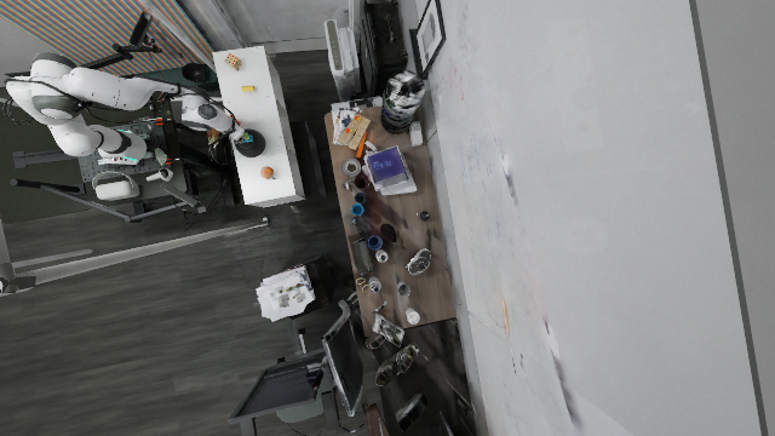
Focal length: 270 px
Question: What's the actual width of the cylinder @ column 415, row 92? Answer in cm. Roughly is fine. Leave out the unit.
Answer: 21

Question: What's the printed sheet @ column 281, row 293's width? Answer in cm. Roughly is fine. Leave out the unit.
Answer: 32

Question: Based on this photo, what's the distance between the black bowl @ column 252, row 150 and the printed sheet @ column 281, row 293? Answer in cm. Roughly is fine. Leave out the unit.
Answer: 91

